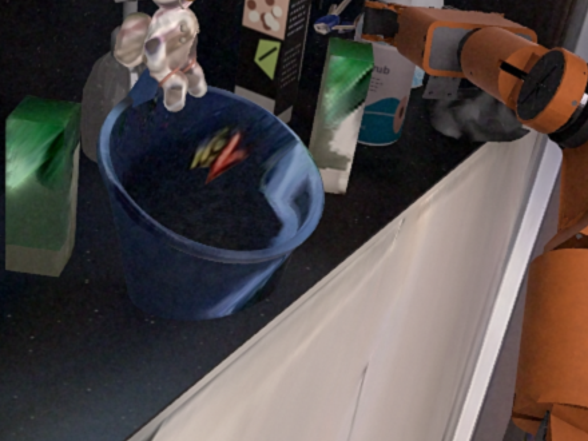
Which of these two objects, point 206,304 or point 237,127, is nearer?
point 206,304

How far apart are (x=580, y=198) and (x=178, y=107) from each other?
0.951 feet

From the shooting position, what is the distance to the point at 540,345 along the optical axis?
1.734 ft

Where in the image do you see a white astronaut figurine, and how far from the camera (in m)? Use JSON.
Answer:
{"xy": [171, 40], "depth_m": 0.709}

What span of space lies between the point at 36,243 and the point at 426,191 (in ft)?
1.27

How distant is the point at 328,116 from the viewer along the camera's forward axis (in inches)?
35.52

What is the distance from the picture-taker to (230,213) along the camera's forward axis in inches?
32.02

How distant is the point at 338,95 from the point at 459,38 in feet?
0.58

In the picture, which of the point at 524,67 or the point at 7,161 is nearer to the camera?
the point at 524,67

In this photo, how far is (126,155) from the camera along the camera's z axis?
0.76 metres

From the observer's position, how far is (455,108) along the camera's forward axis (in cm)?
109.0

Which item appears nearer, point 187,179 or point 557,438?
point 557,438

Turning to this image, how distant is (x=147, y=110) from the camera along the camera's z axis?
2.511 feet

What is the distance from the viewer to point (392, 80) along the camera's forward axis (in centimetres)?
98.7

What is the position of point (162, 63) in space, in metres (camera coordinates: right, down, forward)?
(-0.092, -0.110, 0.711)

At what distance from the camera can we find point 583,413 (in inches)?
19.93

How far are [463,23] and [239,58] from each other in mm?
307

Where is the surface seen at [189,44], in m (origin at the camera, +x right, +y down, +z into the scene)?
(-0.075, -0.125, 0.719)

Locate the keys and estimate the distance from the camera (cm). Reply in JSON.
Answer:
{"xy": [329, 23], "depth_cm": 124.1}

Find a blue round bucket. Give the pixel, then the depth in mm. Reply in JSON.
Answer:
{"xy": [167, 173], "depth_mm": 805}
